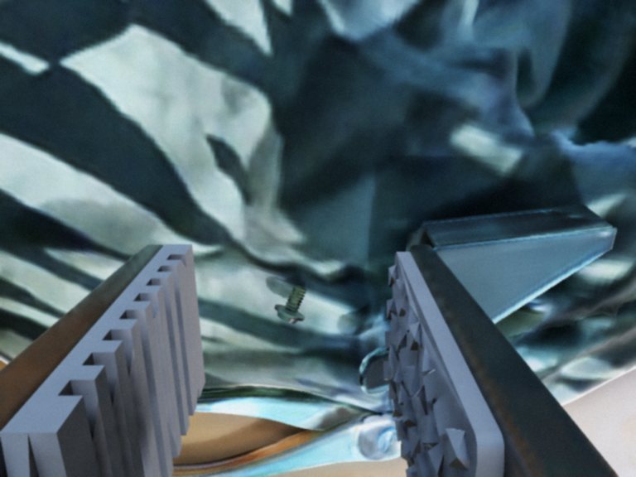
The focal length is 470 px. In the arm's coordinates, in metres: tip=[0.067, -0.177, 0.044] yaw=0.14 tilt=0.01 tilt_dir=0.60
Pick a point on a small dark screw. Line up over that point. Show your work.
Small dark screw: at (283, 311)
Spot straight below the gripper: (300, 204)
Error right in the picture ≈ -0.005 m
Error up in the picture ≈ -0.032 m
Picture right, in the arm's axes = (cos(yaw), sin(yaw)) = (cos(0.14), sin(0.14)) = (0.990, 0.140)
Picture up, in the arm's axes = (-sin(yaw), cos(yaw)) = (-0.140, 0.990)
Move = error right * picture right + error up * picture up = -0.005 * (0.990, 0.140) + (-0.032) * (-0.140, 0.990) = (0.000, -0.032) m
New position = tip + move = (0.067, -0.177) + (0.000, -0.032) = (0.067, -0.209) m
Length of the move = sqrt(0.000^2 + (-0.032)^2) = 0.032 m
Already lined up (within 0.02 m)? 0.032 >= 0.02, so no
